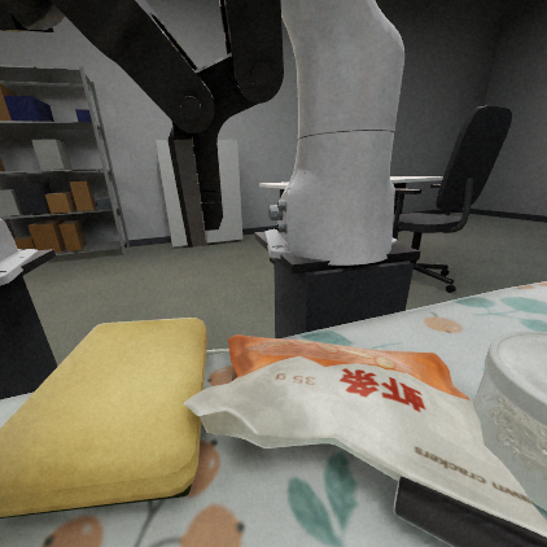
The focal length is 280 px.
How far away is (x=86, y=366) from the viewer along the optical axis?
0.397 ft

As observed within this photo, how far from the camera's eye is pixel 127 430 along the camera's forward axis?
0.09m

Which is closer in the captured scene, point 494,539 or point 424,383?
point 494,539

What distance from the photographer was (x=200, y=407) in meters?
0.09

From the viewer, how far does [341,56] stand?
0.926ft

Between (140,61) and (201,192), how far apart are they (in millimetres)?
35

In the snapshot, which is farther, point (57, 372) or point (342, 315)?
point (342, 315)

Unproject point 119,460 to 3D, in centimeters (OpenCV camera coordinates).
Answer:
(-4.9, 6.0, 8.1)

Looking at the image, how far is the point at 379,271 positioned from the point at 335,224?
3.16 inches

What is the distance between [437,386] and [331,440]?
58 mm

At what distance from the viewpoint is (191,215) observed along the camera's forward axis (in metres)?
0.09

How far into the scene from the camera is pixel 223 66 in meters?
0.07

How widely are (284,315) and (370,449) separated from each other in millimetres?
337

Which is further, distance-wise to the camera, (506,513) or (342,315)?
(342,315)

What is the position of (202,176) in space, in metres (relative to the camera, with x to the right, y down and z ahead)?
(-0.023, -0.030, 0.089)

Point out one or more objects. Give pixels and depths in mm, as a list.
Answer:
- yellow sponge [109, 393]: 105 mm

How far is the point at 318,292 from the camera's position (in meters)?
0.33

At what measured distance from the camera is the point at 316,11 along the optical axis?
10.83 inches
